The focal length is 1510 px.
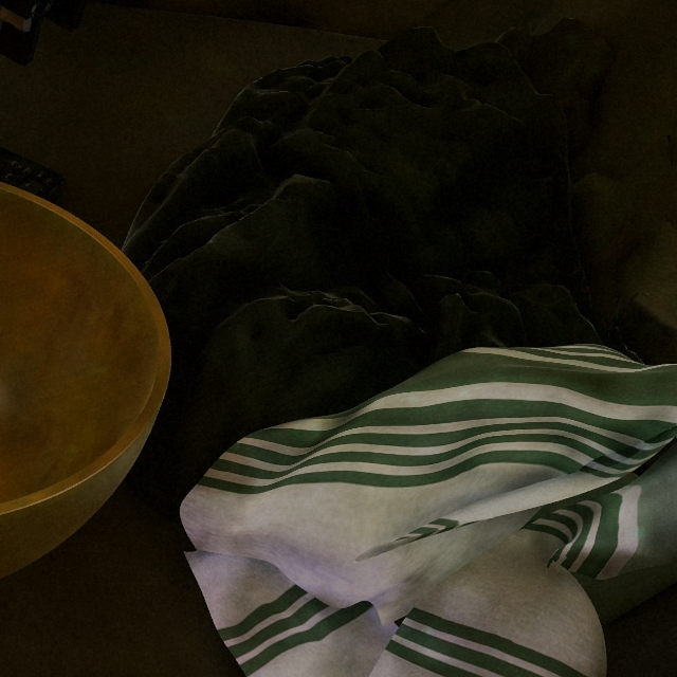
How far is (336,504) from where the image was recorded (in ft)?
2.62

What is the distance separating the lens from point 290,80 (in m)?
1.11

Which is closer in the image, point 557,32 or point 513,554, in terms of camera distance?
point 513,554

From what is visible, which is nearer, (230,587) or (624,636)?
(230,587)

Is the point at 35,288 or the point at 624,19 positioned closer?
the point at 35,288

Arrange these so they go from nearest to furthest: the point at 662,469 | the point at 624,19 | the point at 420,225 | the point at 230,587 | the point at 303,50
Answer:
1. the point at 662,469
2. the point at 230,587
3. the point at 420,225
4. the point at 624,19
5. the point at 303,50

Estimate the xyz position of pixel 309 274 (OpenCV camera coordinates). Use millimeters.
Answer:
(-18, -40, 941)

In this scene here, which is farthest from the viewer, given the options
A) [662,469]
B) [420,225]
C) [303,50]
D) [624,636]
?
[303,50]

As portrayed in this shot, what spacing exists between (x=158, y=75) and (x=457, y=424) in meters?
0.53

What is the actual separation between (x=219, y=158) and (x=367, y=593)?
319mm

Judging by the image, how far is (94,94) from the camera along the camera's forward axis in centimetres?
117.9

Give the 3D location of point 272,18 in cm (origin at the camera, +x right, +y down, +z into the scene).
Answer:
(-5.9, -28.8, 135.8)

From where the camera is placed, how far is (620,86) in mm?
1119

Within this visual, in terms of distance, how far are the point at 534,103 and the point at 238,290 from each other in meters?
0.31

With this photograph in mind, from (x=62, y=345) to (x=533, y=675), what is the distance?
1.067 feet

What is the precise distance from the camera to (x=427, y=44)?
1.10 m

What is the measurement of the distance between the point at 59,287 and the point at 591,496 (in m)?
0.33

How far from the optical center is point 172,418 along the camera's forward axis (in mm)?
886

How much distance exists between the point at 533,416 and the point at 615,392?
45mm

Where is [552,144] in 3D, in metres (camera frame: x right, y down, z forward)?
(0.154, -0.140, 1.087)

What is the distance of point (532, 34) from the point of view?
1270mm

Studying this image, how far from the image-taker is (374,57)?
1.05 m

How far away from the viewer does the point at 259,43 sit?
1.31 metres
